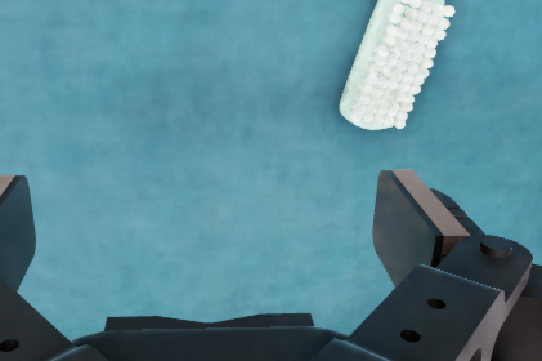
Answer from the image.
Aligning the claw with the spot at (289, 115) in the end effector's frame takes 48 mm to the right and 30 mm down.
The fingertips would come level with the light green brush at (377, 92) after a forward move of 151 mm.
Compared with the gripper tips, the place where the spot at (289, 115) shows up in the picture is higher.
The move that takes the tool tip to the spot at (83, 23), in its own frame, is 59 mm to the left, 19 mm up and 175 mm forward.
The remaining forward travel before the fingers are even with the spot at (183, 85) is 175 mm.
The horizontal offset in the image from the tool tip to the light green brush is 88 mm to the right.
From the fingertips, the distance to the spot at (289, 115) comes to 183 mm.
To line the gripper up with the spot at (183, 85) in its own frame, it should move 9 mm to the left and 14 mm down.
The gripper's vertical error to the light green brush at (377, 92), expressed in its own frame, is 12 mm down.
